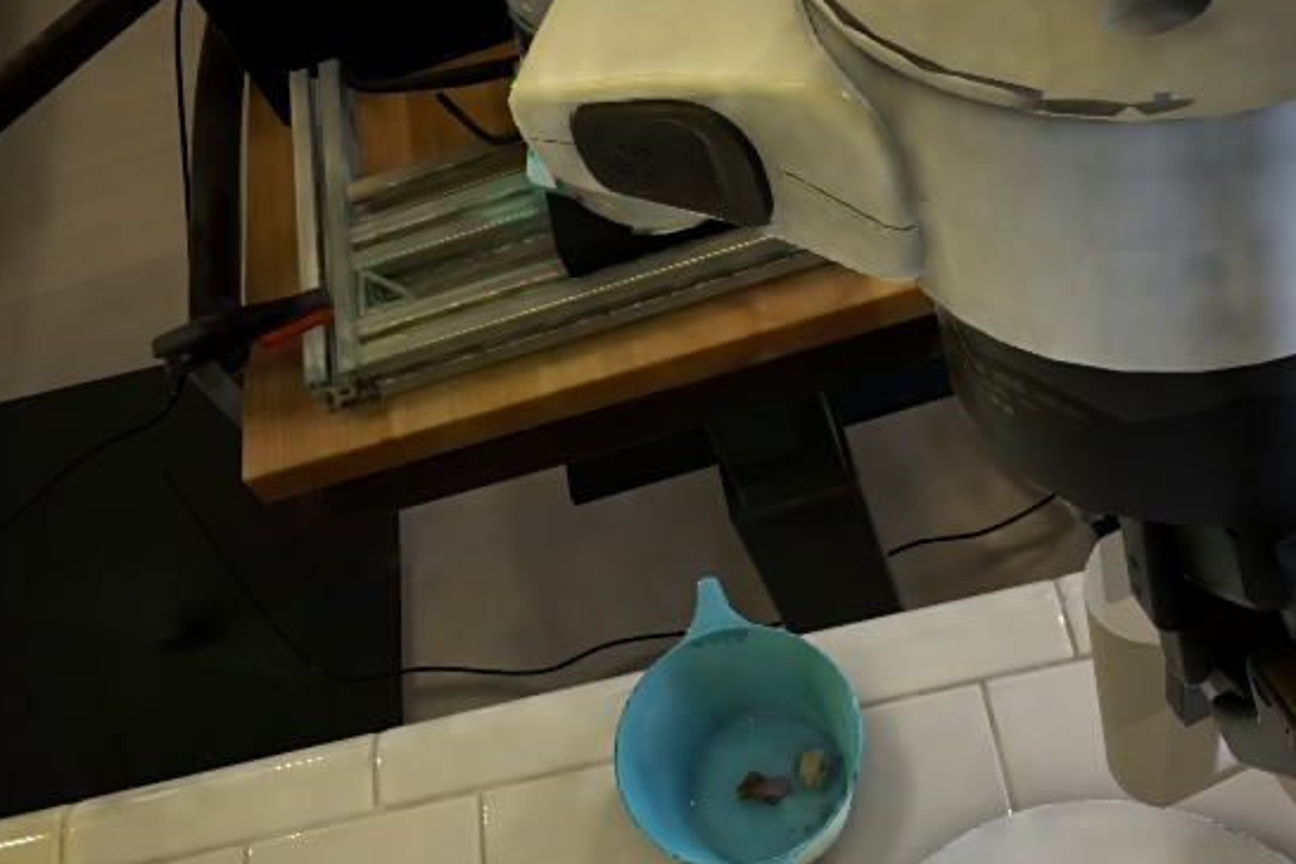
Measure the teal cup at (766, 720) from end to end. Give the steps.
Real size ≈ 9.7 cm
Edges: (681, 861), (813, 644)
Size in the image = √((813 − 681)² + (861 − 644)²) = 254 px
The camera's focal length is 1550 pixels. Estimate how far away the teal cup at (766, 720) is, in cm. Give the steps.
Depth = focal length × real size ÷ size in the image = 1550 × 9.7 ÷ 254 = 59.2 cm
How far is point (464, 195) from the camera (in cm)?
98.5
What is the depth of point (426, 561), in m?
1.88
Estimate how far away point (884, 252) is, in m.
0.20
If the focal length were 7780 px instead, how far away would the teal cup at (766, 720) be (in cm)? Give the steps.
Depth = focal length × real size ÷ size in the image = 7780 × 9.7 ÷ 254 = 297.1 cm
